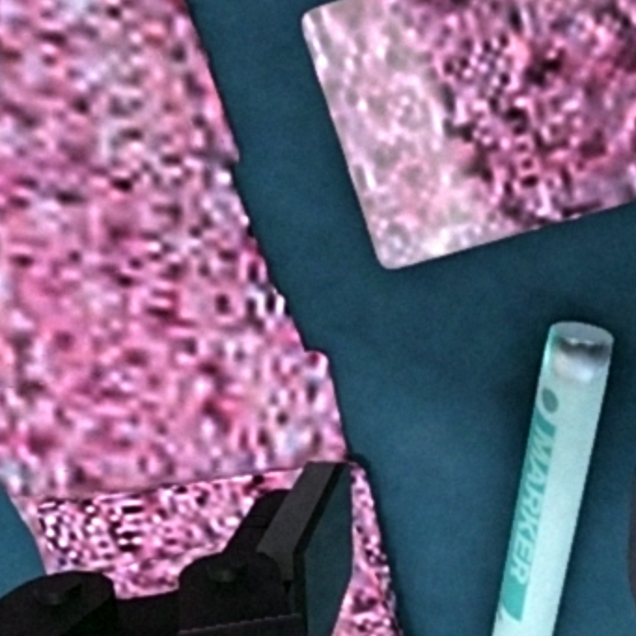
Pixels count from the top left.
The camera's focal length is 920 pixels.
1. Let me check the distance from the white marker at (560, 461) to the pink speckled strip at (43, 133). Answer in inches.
5.4 in
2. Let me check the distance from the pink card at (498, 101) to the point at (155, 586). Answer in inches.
6.0 in
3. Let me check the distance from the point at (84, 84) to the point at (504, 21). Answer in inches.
3.6 in
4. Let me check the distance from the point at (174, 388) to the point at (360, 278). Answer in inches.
2.1 in
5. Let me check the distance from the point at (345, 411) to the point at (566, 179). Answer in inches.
3.1 in
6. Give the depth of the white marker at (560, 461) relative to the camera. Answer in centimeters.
20.6 cm
